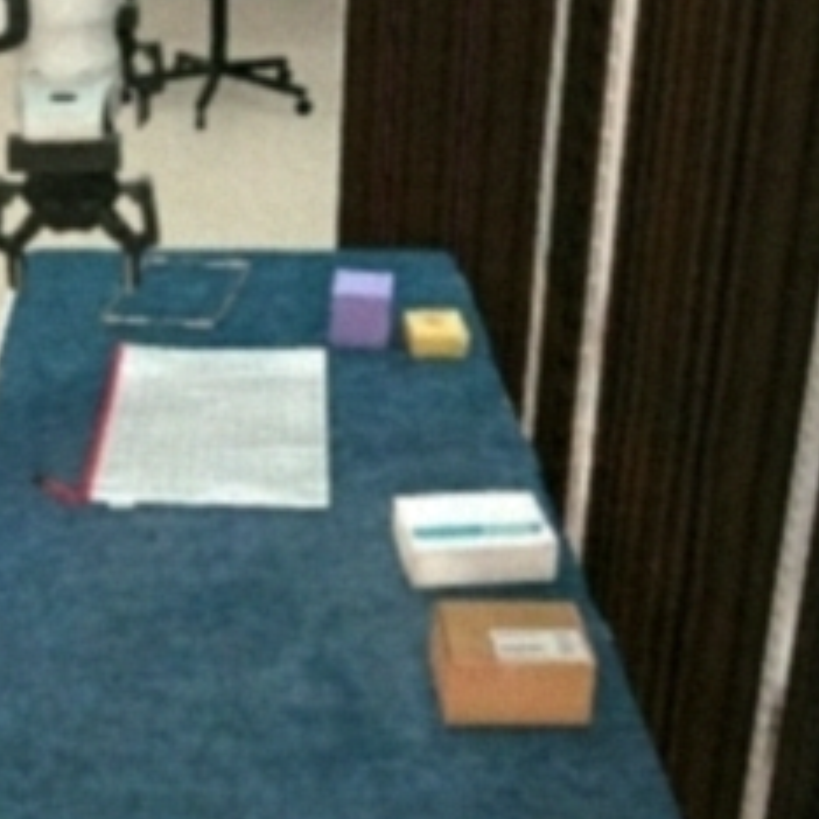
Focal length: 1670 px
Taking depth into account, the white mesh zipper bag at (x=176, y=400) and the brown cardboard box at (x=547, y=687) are 0.7 metres apart.
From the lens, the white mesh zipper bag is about 1.9 metres away.
